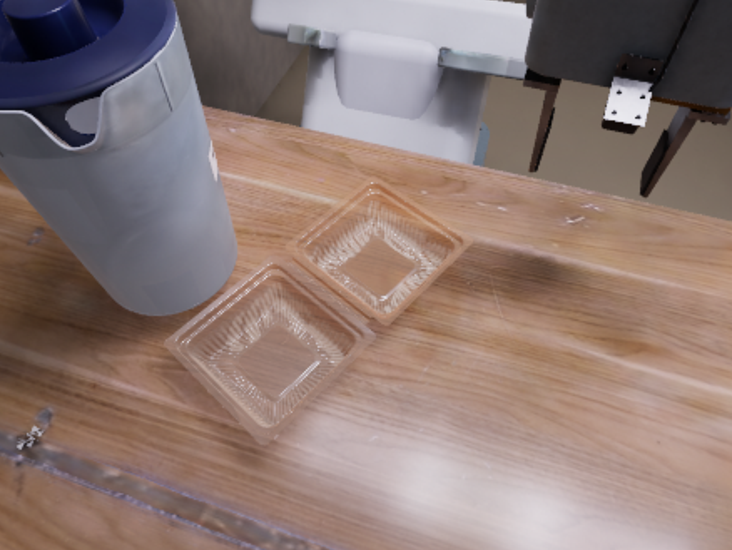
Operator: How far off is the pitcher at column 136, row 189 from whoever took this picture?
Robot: Roughly 1.3 ft.
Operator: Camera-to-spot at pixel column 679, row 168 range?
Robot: Roughly 6.2 ft.
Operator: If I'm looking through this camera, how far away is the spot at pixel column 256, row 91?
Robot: Roughly 6.7 ft.
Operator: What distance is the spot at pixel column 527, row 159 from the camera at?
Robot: Roughly 6.3 ft.
